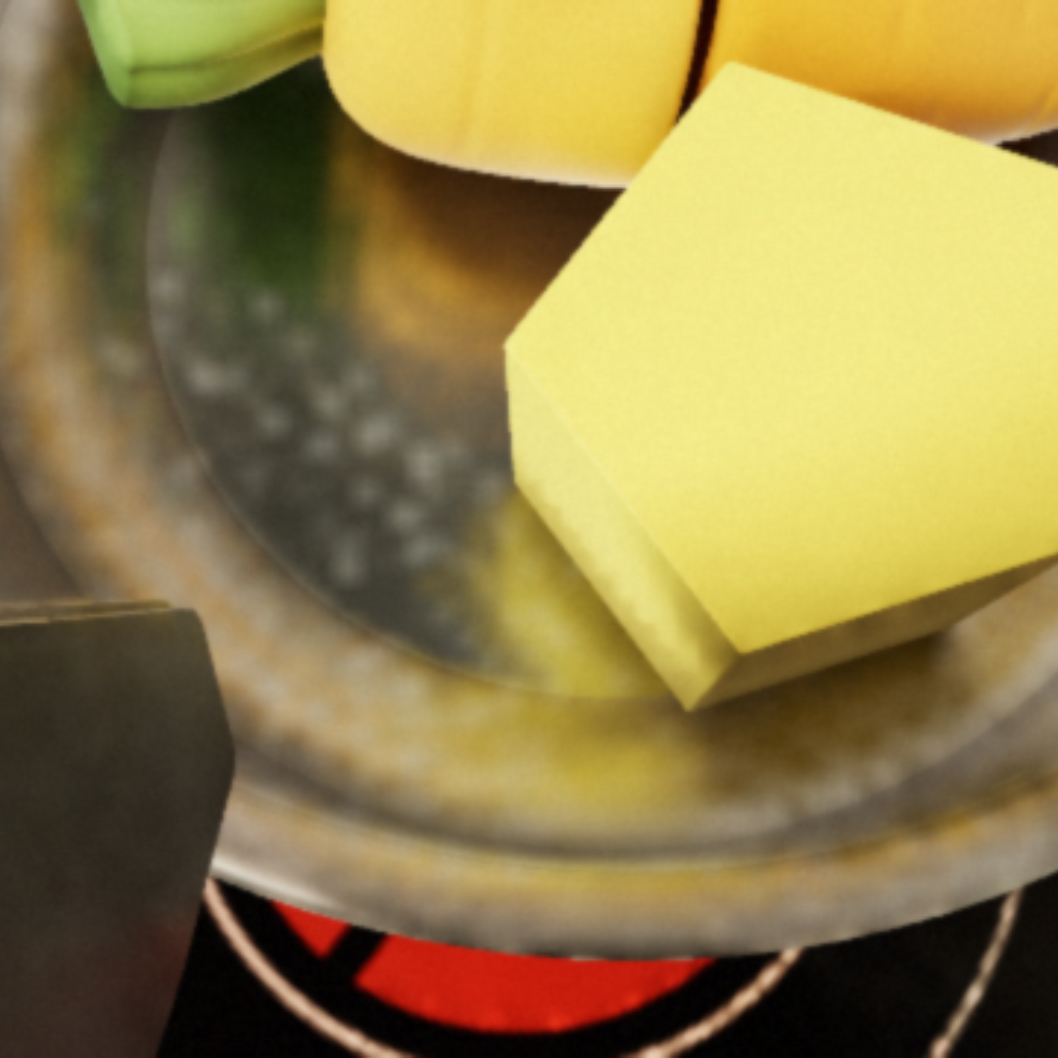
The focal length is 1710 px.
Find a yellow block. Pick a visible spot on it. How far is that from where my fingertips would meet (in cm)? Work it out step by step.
Where the fingertips would meet: at (662, 679), depth ~ 8.8 cm
Yellow block: at (742, 442), depth ~ 11.1 cm
Forward = object depth - fingertip depth = 11.1 - 8.8 = 2.3 cm
Right of the fingertips ~ 0.5 cm
Down from the fingertips ~ -1.3 cm
Straight-line distance = sqrt(forward**2 + right**2 + down**2) = sqrt(2.3**2 + 0.5**2 + (-1.3)**2) = 2.7 cm
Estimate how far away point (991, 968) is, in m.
0.148
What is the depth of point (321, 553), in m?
0.149
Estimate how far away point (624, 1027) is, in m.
0.145
